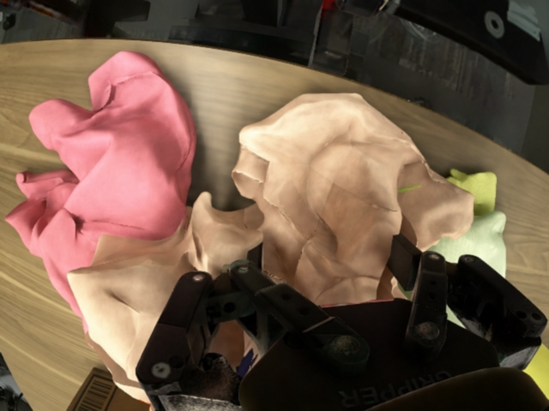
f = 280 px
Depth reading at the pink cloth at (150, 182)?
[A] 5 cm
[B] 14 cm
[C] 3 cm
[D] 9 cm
B
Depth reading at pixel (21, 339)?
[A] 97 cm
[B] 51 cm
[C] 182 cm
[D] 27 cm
D
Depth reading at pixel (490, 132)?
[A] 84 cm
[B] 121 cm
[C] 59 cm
A
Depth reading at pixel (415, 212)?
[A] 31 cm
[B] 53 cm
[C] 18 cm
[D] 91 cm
C
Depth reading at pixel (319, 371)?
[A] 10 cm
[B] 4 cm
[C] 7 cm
C
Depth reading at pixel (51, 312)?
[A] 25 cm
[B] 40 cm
A
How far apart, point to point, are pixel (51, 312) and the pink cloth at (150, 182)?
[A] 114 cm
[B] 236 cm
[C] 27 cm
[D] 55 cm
C
